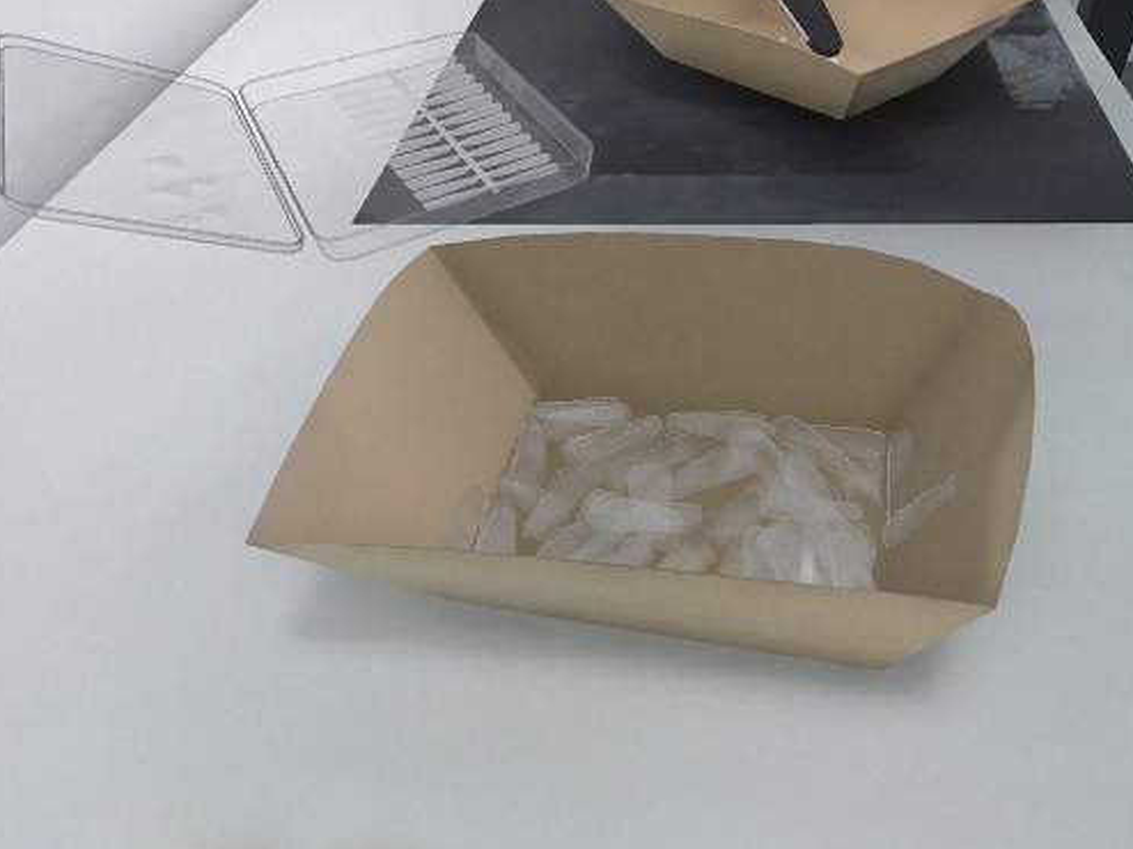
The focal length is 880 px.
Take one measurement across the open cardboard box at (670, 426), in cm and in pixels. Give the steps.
True size ≈ 17.5 cm
Opposite edges: (330, 372), (1027, 484)
Apparent size = √((1027 - 330)² + (484 - 372)²) = 706 px
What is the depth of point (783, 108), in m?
0.427
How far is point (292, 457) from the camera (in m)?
0.214
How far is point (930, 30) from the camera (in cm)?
43.8
